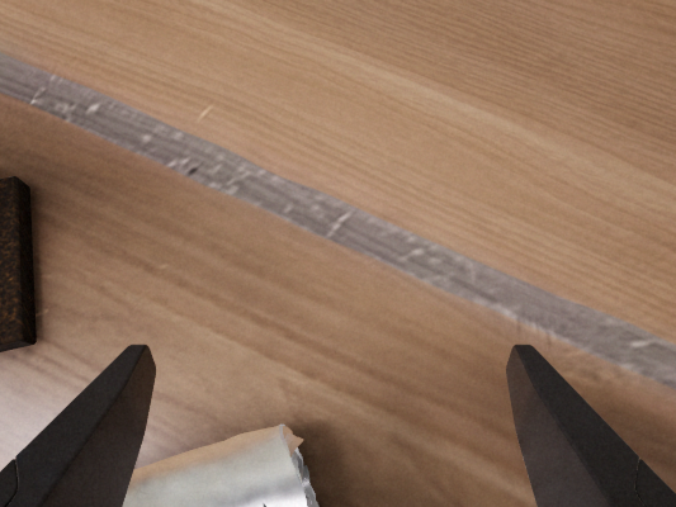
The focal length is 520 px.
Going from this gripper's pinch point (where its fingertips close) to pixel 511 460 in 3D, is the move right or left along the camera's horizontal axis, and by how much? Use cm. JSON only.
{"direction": "right", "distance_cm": 7.8}

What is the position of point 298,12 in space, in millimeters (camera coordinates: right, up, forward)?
(-24, 146, 313)

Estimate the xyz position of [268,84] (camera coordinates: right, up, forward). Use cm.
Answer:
(-4.0, 9.6, 29.5)

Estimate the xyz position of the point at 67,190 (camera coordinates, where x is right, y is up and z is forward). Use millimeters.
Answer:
(-142, 33, 272)

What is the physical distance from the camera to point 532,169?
0.901 feet

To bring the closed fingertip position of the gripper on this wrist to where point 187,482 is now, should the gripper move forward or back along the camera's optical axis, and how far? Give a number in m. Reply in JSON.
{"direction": "forward", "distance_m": 0.056}

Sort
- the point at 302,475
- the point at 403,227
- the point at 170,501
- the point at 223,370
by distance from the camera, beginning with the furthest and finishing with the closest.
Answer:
1. the point at 403,227
2. the point at 223,370
3. the point at 302,475
4. the point at 170,501

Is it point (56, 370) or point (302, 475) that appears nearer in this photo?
point (302, 475)

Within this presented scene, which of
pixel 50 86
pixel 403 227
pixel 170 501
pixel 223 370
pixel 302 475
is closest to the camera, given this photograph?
pixel 170 501

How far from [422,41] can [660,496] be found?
274 mm

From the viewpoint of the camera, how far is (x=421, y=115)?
287mm

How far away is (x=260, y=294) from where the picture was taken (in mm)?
252

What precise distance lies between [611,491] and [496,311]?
165 mm

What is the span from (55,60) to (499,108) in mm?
256

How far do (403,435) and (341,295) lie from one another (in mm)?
70

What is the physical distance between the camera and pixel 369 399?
0.770 feet

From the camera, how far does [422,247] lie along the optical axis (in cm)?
26.0

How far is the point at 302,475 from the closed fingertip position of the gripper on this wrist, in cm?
11.7

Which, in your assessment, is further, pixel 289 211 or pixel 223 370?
pixel 289 211

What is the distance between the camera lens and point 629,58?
299 millimetres

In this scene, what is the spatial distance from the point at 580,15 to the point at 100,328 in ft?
1.051

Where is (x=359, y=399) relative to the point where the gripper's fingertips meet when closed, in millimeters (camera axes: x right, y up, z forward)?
(11, -41, 109)

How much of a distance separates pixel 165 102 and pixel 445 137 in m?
0.157

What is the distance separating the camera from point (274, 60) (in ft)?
0.985

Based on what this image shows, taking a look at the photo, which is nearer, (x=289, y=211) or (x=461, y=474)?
(x=461, y=474)

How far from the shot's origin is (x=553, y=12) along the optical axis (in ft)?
1.021

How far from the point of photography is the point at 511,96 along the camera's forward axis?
0.290 meters
